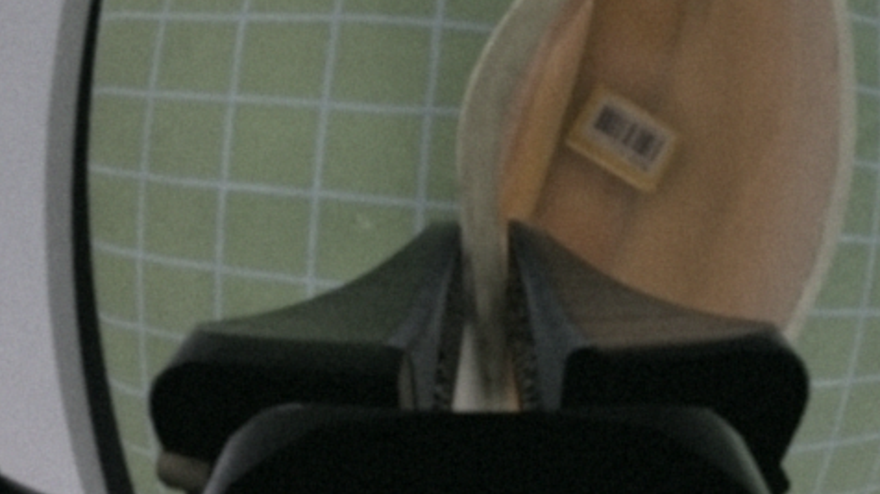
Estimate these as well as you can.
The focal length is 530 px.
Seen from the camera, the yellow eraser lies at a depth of 166 mm.
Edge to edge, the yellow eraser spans 22 mm.
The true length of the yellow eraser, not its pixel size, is 33 mm.
